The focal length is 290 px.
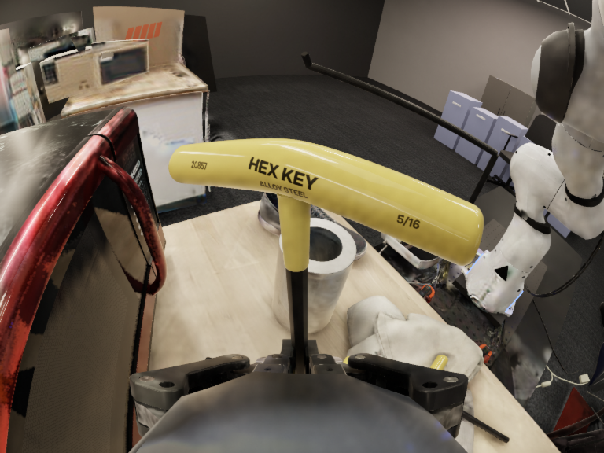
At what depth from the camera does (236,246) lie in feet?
1.80

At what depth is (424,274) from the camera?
0.70 m

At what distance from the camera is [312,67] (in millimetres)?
758

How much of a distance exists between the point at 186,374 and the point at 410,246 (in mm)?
734

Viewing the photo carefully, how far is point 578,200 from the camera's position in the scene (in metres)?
0.33

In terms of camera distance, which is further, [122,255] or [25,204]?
[122,255]

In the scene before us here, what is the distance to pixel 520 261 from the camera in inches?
19.24

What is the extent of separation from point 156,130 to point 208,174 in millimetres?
1525

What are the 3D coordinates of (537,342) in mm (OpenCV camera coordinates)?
(661, 326, 564)

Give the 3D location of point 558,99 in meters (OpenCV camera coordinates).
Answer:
(0.259, -0.128, 0.185)

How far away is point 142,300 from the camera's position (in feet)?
1.14

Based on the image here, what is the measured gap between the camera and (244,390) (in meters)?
0.04

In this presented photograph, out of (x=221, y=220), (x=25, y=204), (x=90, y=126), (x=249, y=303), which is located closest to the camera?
(x=25, y=204)

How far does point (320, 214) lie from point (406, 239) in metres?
0.47

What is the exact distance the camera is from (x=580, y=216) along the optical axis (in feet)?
1.14

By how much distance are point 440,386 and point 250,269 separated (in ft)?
1.49

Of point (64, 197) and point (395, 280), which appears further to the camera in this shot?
point (395, 280)
